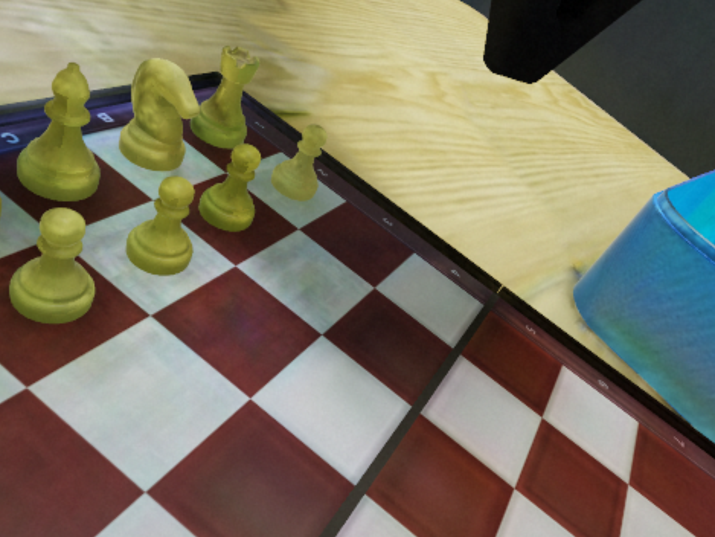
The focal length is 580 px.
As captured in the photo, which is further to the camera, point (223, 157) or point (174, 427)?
point (223, 157)

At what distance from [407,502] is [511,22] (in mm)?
94

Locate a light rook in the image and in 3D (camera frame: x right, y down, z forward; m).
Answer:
[238,69], at (-0.031, -0.051, 0.155)

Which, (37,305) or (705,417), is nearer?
(37,305)

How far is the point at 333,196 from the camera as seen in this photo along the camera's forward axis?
0.174 meters

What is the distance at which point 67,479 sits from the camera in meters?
0.087

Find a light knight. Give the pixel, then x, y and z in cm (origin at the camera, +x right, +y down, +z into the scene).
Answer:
[157, 109], at (-4.7, -3.7, 14.1)

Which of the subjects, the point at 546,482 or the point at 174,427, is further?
the point at 546,482

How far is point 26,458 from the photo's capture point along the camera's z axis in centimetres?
8.7

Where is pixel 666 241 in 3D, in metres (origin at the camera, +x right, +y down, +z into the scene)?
(0.105, -0.009, 0.193)

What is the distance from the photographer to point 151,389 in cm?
10.3

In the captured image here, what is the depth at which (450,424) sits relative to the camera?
0.415 feet

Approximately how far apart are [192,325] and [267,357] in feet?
0.052

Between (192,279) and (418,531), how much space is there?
6.8 cm

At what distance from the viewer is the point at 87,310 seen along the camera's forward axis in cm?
10.9

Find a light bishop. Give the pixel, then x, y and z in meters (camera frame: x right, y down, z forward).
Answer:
(60,153), at (-0.060, -0.023, 0.123)

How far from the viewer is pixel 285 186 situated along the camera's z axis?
0.162 m

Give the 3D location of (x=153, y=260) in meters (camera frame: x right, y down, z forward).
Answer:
(-0.041, -0.002, 0.120)

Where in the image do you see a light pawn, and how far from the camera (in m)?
[299,183], 0.162 m

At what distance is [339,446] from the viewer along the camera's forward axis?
0.111 m

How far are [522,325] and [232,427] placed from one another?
0.095m
